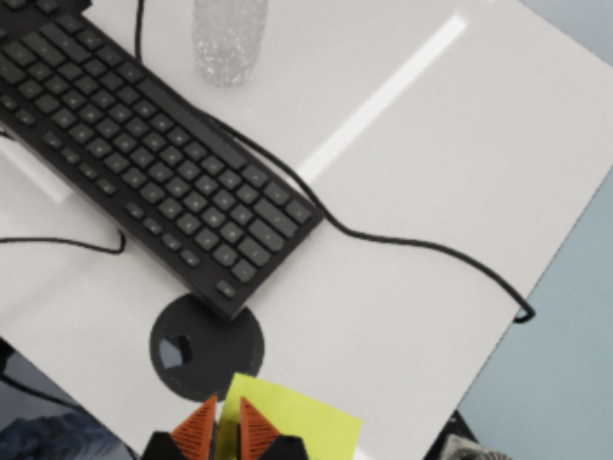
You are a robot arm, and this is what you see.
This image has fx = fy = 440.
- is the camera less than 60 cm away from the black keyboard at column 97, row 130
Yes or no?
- yes
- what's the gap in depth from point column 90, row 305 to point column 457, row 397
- Point column 457, row 397 is 4.9 cm farther back.
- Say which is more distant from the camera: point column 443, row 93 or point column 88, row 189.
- Point column 443, row 93, by depth.
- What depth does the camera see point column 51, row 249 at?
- Somewhere near 33.2 cm.
